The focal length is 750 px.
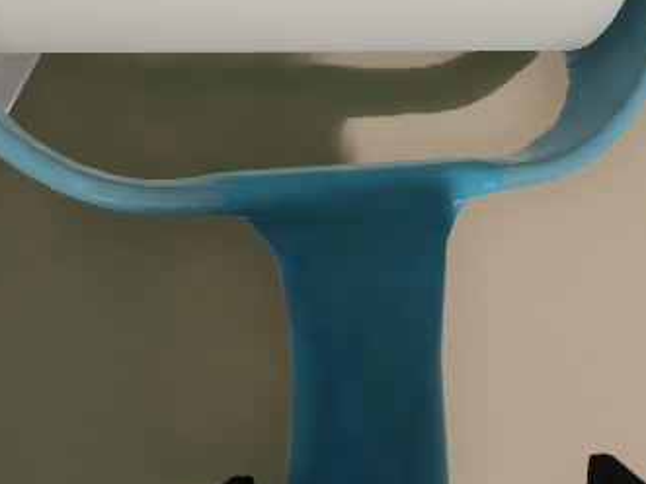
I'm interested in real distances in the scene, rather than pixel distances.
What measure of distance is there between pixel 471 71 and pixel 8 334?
99 mm

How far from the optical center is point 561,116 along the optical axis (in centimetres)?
12.6

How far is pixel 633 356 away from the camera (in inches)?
6.01

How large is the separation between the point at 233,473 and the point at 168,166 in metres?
0.06

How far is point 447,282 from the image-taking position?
149 mm

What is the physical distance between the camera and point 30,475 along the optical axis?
5.88 inches

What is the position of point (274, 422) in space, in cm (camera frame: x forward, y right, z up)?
(15.0, -0.9, -3.4)

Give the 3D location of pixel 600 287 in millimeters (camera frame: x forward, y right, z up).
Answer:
(151, 58, -10)

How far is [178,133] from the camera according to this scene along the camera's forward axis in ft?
0.47

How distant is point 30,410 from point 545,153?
0.339ft

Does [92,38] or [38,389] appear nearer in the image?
[92,38]

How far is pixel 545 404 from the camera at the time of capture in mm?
153

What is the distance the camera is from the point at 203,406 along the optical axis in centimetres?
15.0

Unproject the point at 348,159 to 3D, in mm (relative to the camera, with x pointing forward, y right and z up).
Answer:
(146, 5, 16)

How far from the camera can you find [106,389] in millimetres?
148

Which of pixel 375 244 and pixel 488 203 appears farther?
pixel 488 203

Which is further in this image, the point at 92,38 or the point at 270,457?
the point at 270,457

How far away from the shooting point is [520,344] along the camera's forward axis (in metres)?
0.15

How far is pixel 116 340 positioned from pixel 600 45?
0.339 ft

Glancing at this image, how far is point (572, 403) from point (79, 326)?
0.319 feet

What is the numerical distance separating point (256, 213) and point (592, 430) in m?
0.10
